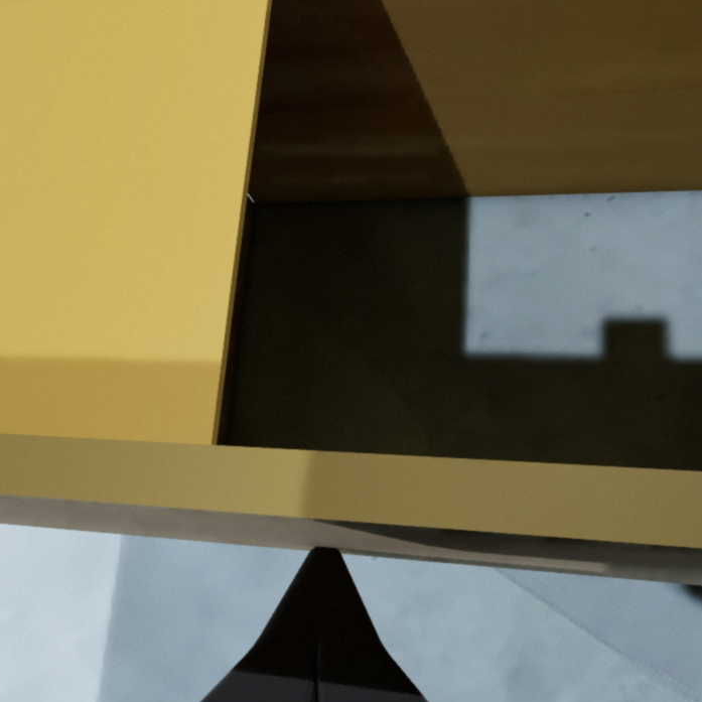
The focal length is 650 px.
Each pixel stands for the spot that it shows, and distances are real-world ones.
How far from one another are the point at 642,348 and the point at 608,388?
3.8cm

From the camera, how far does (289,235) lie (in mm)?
560

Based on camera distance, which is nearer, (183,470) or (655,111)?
(183,470)

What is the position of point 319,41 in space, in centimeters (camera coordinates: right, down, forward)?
(-1.8, -17.6, 36.9)

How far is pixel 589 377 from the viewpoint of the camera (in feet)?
1.575

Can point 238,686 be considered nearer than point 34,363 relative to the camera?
Yes

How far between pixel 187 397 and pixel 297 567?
33.3 centimetres

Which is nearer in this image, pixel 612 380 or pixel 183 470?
pixel 183 470

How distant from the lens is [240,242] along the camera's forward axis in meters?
0.205

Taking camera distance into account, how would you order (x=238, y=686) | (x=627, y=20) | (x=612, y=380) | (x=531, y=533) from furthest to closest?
1. (x=612, y=380)
2. (x=627, y=20)
3. (x=238, y=686)
4. (x=531, y=533)

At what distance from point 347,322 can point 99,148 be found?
1.061 feet

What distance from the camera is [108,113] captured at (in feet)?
0.731

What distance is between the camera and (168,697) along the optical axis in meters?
0.486

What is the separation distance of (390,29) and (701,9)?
15.8 centimetres

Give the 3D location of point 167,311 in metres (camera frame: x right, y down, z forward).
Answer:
(-0.056, -0.012, 0.200)

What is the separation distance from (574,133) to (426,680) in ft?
1.270

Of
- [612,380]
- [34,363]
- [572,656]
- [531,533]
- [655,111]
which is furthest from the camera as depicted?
[612,380]

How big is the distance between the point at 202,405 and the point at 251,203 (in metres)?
0.408

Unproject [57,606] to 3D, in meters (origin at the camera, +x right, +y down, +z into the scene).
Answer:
(-0.232, 0.203, 0.520)

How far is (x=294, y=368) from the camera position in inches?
20.83

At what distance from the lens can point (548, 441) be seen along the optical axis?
47.5cm

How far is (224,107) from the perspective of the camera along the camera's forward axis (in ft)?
0.705

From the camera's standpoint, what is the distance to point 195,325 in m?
0.197
